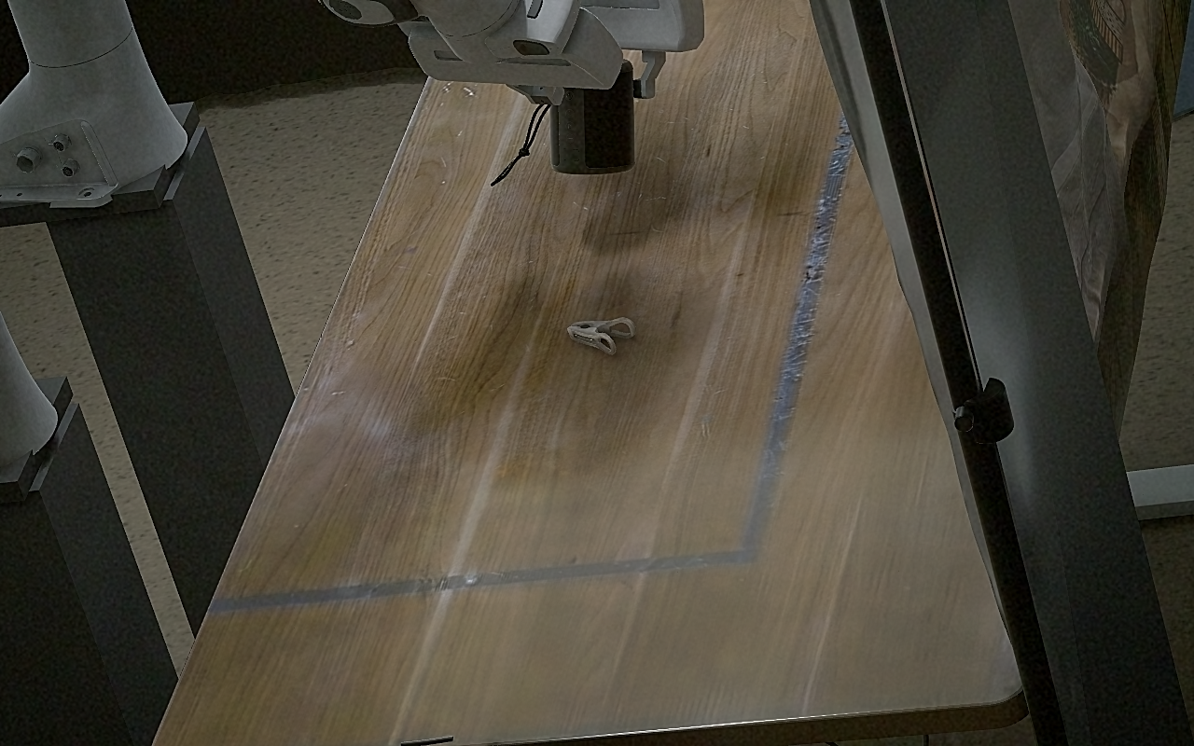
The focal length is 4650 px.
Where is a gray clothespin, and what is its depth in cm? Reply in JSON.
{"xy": [598, 332], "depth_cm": 421.9}
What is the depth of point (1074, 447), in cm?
365.6
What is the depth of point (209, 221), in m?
4.749
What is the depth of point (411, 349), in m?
4.294
